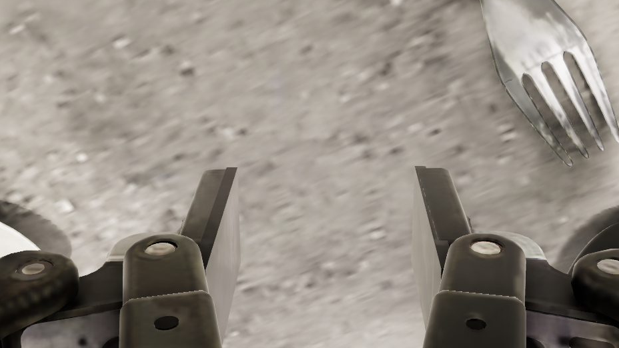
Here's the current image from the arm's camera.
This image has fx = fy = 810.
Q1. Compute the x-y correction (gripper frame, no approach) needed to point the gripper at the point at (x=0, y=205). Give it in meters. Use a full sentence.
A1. The in-plane displacement from the gripper axis to the point at (x=0, y=205) amounts to 0.103 m left and 0.032 m down.

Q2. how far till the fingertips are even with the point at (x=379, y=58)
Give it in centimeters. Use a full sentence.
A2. Counting only the direction the gripper points, the point at (x=379, y=58) is ahead of the jaw tips by 7.0 cm.

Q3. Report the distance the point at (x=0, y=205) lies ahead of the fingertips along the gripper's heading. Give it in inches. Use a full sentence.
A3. The approach-axis offset between the TCP and the point at (x=0, y=205) is 3.0 in.

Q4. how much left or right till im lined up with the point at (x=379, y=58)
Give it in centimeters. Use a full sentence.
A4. Taken left-right from the claw, the point at (x=379, y=58) is located 1.5 cm right.

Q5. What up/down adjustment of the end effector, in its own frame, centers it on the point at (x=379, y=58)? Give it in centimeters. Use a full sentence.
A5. The up/down offset of the point at (x=379, y=58) from the tool axis, in the gripper's frame, is 1.7 cm up.

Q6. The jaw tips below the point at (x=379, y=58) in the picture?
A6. Yes.

